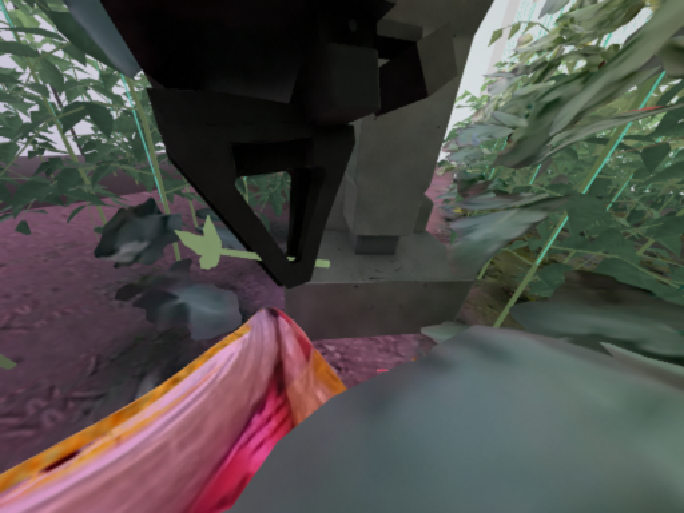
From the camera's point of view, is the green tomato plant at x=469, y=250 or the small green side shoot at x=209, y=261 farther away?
the green tomato plant

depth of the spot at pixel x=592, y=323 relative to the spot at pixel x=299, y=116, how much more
5.2 in

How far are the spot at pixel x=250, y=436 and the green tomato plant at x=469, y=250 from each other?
12.8 in

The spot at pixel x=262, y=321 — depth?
11.2 in

